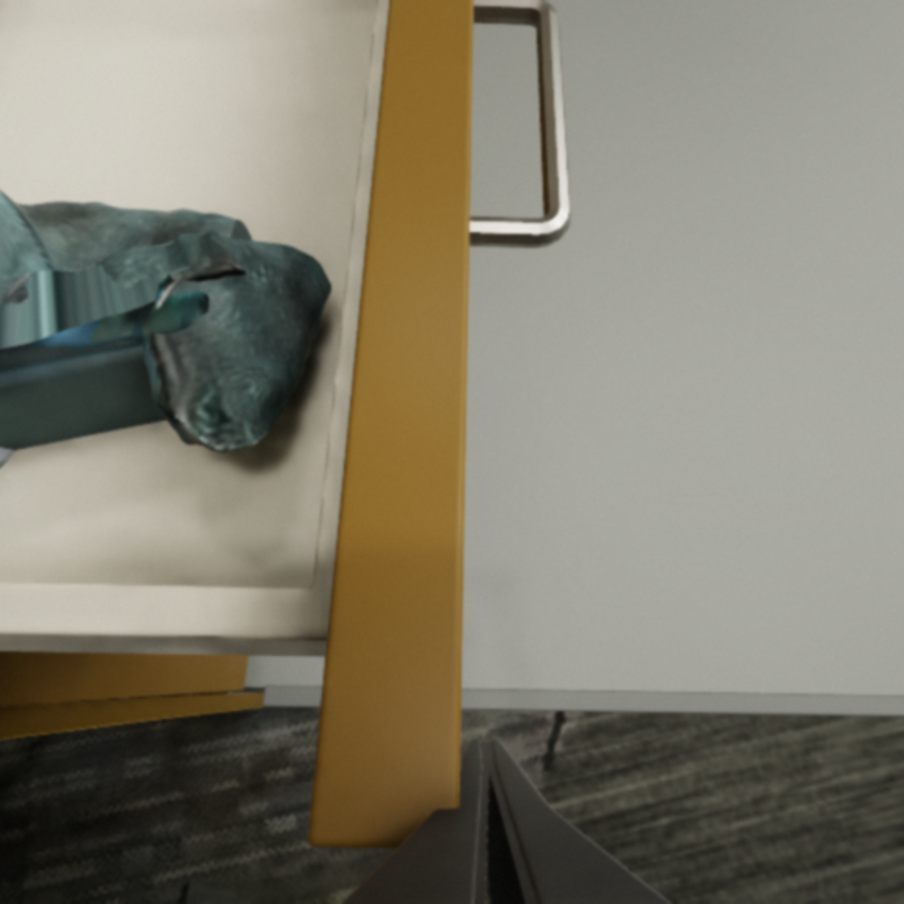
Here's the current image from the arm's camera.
1. How far left or right of the fingertips is pixel (215, 275)? A rough figure will do. Answer in a sentence.
It comes to 8 centimeters left.
2. How far left or right of the fingertips is pixel (49, 435)? A rough figure will do. Answer in a sentence.
It comes to 16 centimeters left.
3. How far left or right of the fingertips is pixel (7, 160)? A rough figure will do. Answer in a sentence.
It comes to 22 centimeters left.
4. If we only count the gripper's forward direction, how far is pixel (215, 275) from the fingertips? A rough figure will do. Tell me briefly.
12 centimeters or so.
5. What's the image-vertical offset of pixel (7, 160) from the gripper's line in the wrist camera? A rough figure will do. Answer in a sentence.
Jog 10 centimeters up.
6. How far forward of the tool tip is pixel (7, 160), along the tool axis? A rough figure will do. Tell me briefly.
24 centimeters forward.
